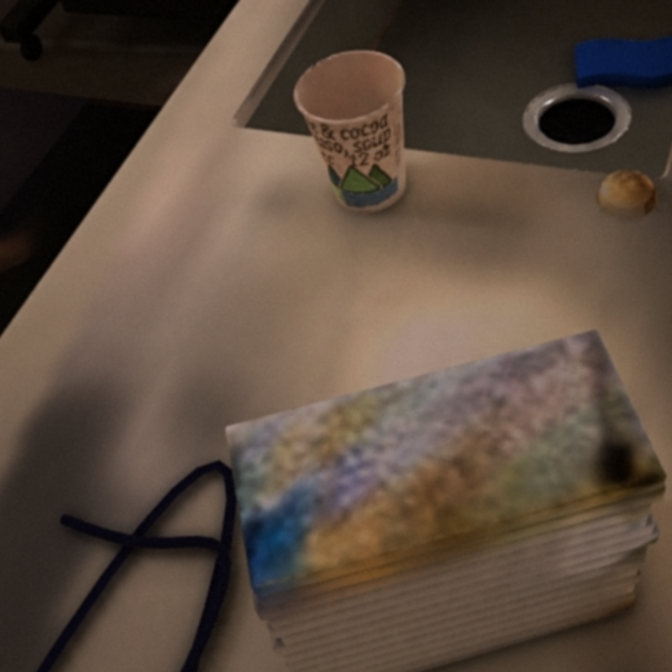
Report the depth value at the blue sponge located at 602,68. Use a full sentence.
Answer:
The picture puts the blue sponge located at 602,68 at a depth of 111.4 centimeters.
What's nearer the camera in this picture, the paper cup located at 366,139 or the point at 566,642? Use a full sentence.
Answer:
Between the paper cup located at 366,139 and the point at 566,642, the lens is nearest to the point at 566,642.
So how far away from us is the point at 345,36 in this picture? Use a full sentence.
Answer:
Measured from the camera, the point at 345,36 is 114.9 centimeters away.
